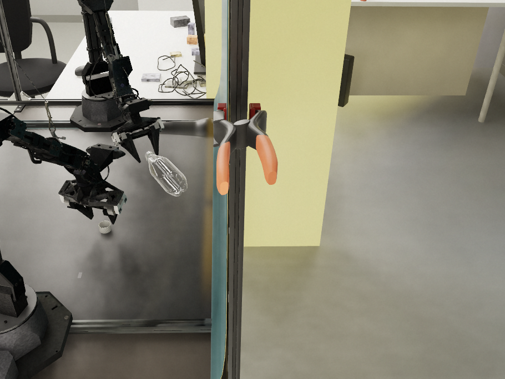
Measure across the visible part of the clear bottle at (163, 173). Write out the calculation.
True size ≈ 6.4 cm
Opposite edges: (156, 180), (173, 165)
Apparent size = √((173 - 156)² + (180 - 165)²) = 23 px
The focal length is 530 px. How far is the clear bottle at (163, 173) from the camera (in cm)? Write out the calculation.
Distance = focal length · true size / apparent size = 530 · 6.4 / 23 = 147.5 cm
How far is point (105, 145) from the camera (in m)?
1.263
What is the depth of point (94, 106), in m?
1.717
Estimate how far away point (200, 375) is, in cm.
98.4
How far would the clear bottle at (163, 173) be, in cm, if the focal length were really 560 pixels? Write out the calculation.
Distance = focal length · true size / apparent size = 560 · 6.4 / 23 = 155.8 cm
